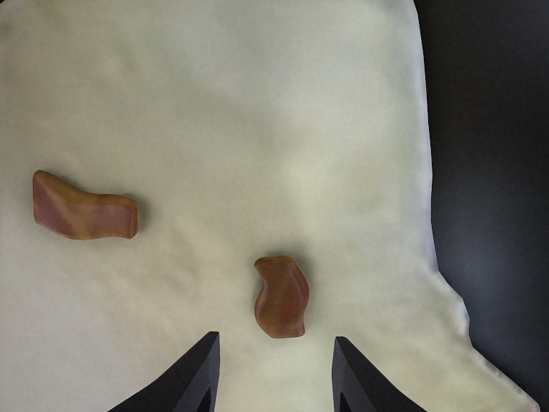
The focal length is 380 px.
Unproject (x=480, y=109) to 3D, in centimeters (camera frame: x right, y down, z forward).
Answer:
(5.9, -2.8, 10.9)

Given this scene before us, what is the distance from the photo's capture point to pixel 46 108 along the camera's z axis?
10.6cm

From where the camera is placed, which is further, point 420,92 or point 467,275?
point 467,275

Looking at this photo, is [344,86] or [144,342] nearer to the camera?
[344,86]

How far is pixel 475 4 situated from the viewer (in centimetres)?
10.0

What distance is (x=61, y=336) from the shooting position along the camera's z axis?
13.5cm

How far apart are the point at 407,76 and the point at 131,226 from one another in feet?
0.287

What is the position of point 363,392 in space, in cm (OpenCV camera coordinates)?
(1.8, 3.7, 7.6)

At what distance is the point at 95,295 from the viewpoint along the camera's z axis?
0.420 feet

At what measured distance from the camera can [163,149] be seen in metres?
0.108

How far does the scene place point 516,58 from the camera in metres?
0.104

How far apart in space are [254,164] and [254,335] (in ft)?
0.201

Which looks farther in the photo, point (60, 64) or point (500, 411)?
point (500, 411)

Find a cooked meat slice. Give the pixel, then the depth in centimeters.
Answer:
(289, 282), 11.7 centimeters

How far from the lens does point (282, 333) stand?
0.127m

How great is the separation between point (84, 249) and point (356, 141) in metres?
0.091

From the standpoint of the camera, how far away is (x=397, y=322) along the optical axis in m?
0.129

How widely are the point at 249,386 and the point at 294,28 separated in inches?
4.78
